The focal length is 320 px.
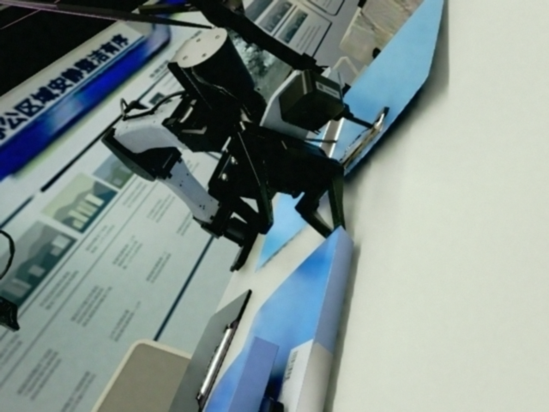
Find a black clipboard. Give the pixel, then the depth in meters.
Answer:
(198, 392), 0.466 meters

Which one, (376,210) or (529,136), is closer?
(529,136)

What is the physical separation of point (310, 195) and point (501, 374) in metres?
0.24

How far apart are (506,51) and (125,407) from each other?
1.55 meters

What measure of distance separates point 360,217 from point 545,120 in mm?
149

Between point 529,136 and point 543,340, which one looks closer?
point 543,340

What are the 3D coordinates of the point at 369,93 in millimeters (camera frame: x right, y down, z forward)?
(130, -154, 441)

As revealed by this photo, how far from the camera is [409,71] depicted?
31.6 cm

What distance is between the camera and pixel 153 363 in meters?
1.37

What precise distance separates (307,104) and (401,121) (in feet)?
0.35

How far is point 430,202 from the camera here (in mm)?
191

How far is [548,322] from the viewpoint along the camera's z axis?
99 mm

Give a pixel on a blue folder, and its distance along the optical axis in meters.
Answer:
[232,396], 0.186 meters

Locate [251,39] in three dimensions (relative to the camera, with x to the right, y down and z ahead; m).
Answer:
(-0.068, -0.494, 0.953)

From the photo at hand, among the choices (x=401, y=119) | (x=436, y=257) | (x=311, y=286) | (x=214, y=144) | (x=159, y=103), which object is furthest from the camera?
(x=159, y=103)

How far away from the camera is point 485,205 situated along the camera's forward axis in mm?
149

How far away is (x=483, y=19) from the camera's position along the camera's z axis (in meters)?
0.25

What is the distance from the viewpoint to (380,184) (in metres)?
0.27

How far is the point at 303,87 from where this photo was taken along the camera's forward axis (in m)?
0.25
